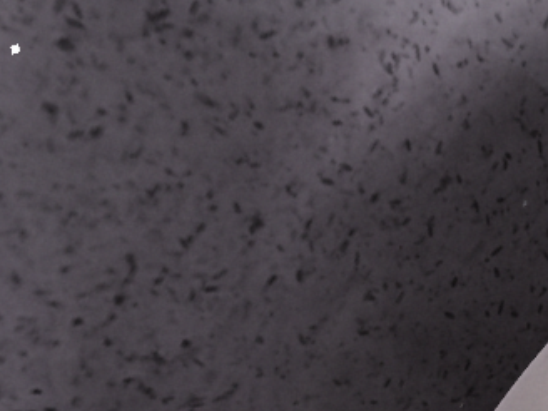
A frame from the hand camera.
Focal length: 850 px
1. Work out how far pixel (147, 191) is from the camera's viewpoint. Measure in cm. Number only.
15.6
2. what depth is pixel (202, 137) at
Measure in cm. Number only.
15.8
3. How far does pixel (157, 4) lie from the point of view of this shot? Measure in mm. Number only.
149
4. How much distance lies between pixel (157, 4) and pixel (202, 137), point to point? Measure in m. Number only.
0.024
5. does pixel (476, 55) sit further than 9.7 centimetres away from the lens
Yes.
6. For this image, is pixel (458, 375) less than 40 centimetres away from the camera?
Yes.
